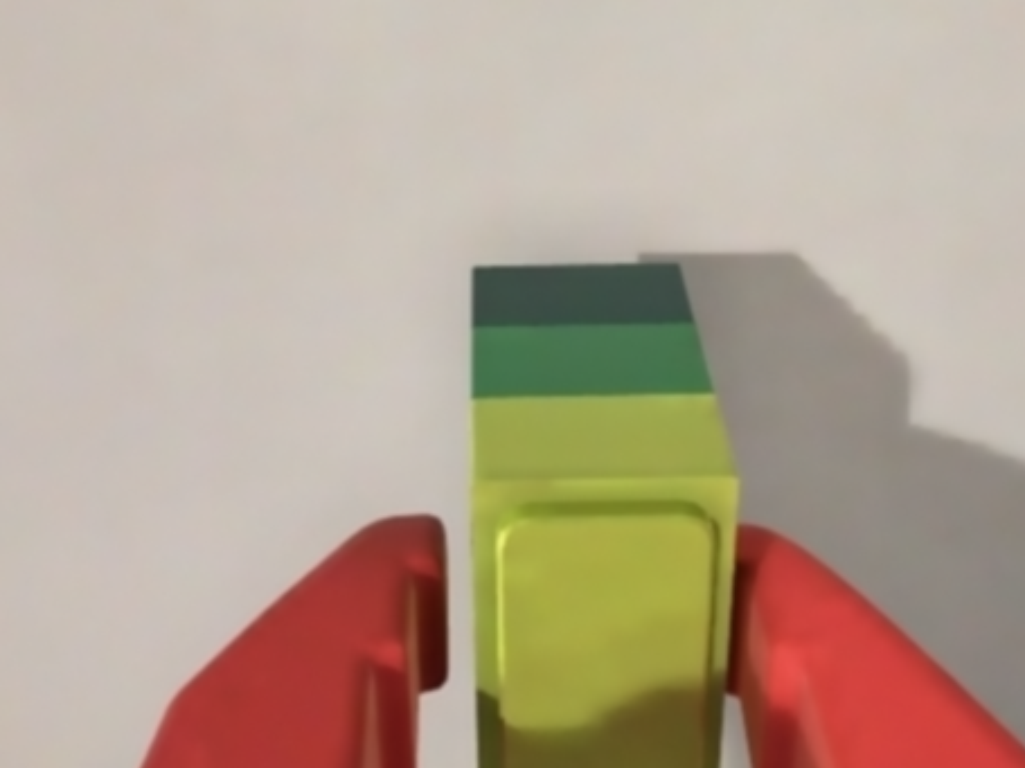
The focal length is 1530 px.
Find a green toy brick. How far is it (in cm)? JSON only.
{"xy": [568, 514], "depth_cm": 8.9}
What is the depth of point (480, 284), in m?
0.112
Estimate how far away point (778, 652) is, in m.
0.091
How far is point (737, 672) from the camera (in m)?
0.103
